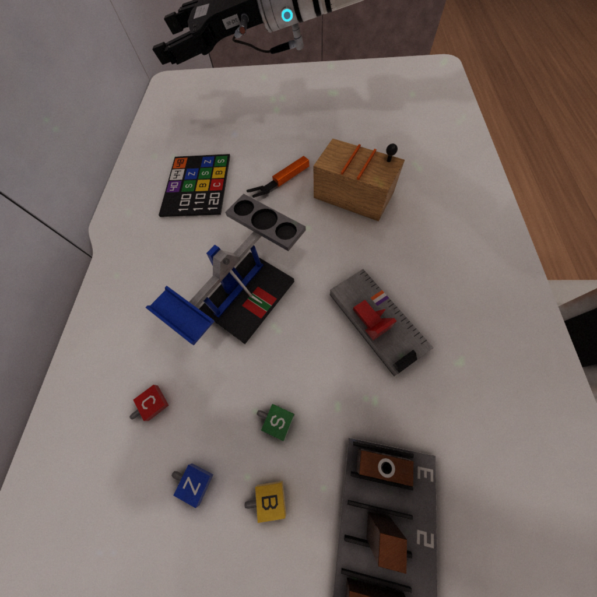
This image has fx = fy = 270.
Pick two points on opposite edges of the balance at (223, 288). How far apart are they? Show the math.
Real span ≈ 15.9 cm
Edge pixels: (184, 338), (283, 215)
Apparent span = √((283 − 184)² + (338 − 215)²) = 158 px
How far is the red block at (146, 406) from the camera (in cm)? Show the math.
Real span ≈ 2.7 cm
Edge pixels: (139, 395), (154, 416)
Apparent span = √((154 − 139)² + (416 − 395)²) = 26 px
Distance from the camera = focal length × real span / apparent span = 270 × 2.7 / 26 = 28.0 cm
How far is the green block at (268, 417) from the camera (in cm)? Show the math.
Real span ≈ 3.6 cm
Edge pixels: (256, 412), (289, 427)
Apparent span = √((289 − 256)² + (427 − 412)²) = 36 px
Distance from the camera = focal length × real span / apparent span = 270 × 3.6 / 36 = 27.0 cm
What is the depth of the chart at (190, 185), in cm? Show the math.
Real span ≈ 9.1 cm
Edge pixels: (166, 186), (225, 184)
Apparent span = √((225 − 166)² + (186 − 184)²) = 59 px
Distance from the camera = focal length × real span / apparent span = 270 × 9.1 / 59 = 41.6 cm
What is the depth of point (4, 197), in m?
0.291
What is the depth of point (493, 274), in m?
0.322
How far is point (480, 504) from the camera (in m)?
0.234
